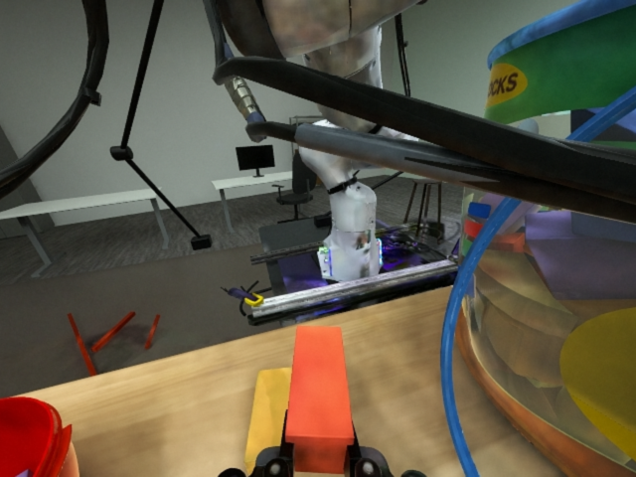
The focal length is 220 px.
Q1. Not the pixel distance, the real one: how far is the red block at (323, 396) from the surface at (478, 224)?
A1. approximately 15.9 cm

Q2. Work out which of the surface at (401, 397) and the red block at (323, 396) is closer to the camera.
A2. the red block at (323, 396)

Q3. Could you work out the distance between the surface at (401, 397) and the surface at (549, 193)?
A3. approximately 25.3 cm

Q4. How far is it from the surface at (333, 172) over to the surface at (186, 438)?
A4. approximately 46.2 cm

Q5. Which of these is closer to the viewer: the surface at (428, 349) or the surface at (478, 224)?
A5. the surface at (478, 224)

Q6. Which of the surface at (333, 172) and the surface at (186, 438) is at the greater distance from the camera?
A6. the surface at (333, 172)

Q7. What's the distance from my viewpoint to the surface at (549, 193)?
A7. approximately 3.0 cm

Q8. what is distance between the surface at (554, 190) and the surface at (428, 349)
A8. approximately 29.2 cm

